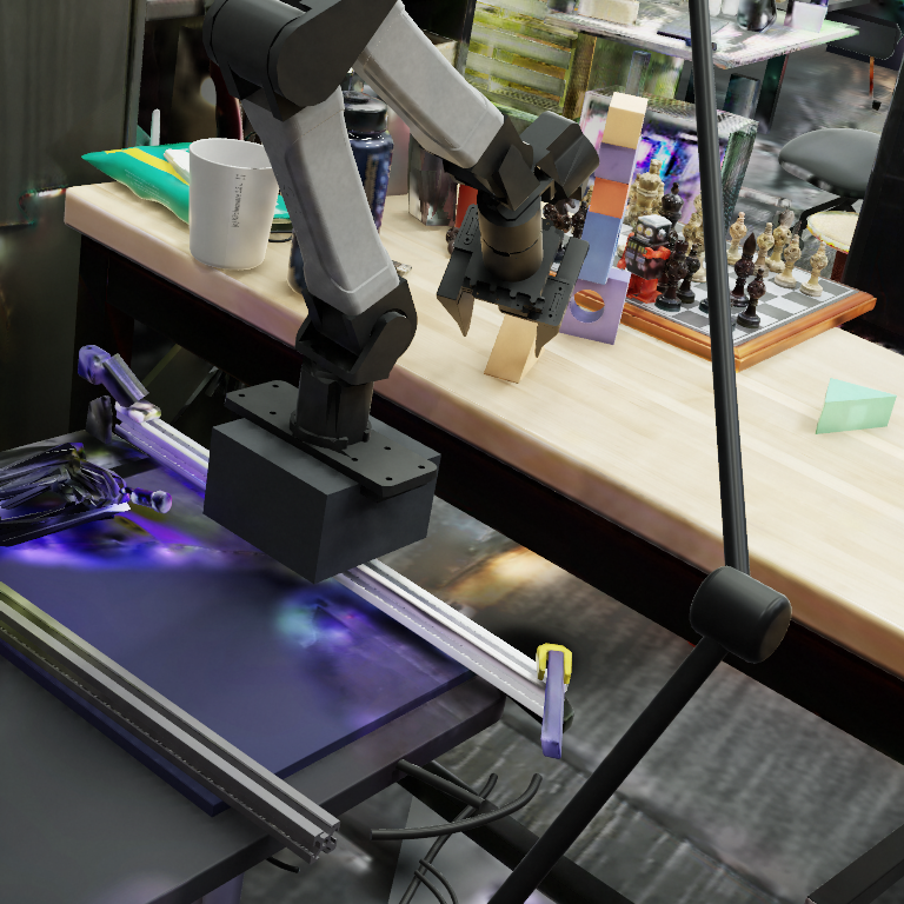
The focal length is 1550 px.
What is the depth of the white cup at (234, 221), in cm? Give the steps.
Real size ≈ 14.7 cm
Endpoints: (234, 138), (234, 269)
Size in the image = 269 - 138 = 131 px
Distance from the camera = focal length × real size / size in the image = 1550 × 14.7 / 131 = 173.9 cm
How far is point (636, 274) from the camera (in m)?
1.776
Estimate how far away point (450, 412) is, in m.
1.500
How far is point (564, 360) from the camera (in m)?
1.625
